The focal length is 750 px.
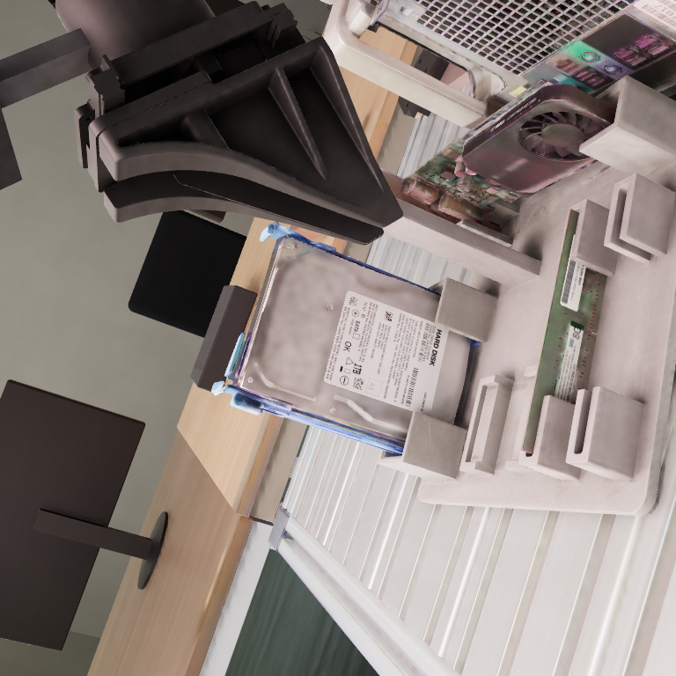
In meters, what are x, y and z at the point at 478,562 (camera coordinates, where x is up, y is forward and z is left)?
(-0.129, 0.429, -0.080)

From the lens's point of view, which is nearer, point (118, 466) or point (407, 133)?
point (407, 133)

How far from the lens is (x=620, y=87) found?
1.231 feet

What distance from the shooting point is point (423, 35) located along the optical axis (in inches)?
18.07

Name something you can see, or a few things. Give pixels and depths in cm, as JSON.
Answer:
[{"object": "hard drive", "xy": [322, 363], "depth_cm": 46.1}, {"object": "green ram stick", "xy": [569, 319], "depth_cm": 38.5}]

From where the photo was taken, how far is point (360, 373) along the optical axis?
0.47 m

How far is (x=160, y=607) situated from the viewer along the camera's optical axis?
5.277 feet

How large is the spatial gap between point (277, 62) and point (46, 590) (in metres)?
1.86

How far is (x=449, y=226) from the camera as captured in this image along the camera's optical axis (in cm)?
45.0

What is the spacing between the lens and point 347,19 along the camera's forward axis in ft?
1.54

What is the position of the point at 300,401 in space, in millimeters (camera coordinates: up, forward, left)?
(-39, 454, 23)

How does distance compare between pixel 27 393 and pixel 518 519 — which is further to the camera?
pixel 27 393

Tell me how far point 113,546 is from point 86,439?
27.6cm

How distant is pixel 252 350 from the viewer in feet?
1.48

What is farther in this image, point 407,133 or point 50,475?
point 50,475

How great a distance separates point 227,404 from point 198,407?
41.0 centimetres

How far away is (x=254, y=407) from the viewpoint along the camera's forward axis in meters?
0.45

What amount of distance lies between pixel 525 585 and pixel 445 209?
25.0cm
